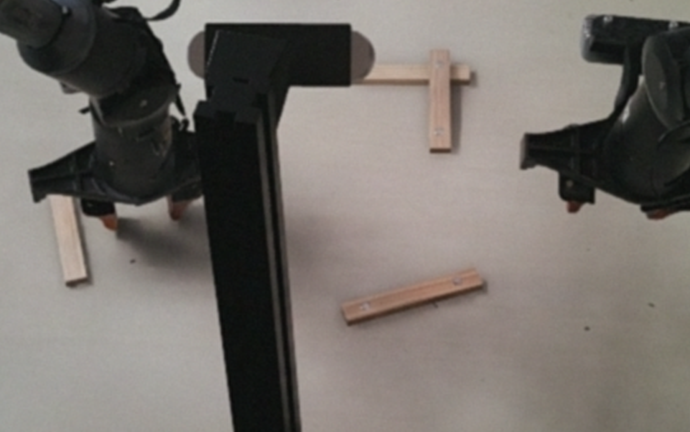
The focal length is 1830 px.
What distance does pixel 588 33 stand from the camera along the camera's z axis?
123.9 centimetres

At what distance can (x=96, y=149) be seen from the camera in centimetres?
139.1

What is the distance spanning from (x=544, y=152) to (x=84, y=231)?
16.27 inches

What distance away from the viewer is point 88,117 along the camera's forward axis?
1.554 m

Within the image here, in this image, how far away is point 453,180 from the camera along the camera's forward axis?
149.2 cm

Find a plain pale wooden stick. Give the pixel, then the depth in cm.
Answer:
[60,211], 147.3 cm

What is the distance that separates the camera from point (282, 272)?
923 millimetres

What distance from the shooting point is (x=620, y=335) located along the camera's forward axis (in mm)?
1380

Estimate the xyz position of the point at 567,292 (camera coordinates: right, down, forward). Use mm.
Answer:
(171, 59, 1409)

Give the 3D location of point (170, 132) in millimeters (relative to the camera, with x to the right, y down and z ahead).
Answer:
(-128, -61, 1340)

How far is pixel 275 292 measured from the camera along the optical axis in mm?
913

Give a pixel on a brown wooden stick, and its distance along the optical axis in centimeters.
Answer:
(432,289), 140.6 centimeters

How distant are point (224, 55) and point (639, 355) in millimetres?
610

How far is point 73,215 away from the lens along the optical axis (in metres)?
1.470

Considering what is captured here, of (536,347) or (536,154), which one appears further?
(536,347)

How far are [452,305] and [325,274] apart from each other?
0.339 ft

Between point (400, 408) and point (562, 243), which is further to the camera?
point (562, 243)

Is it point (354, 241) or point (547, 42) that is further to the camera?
point (547, 42)

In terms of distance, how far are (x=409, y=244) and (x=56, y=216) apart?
0.935 ft
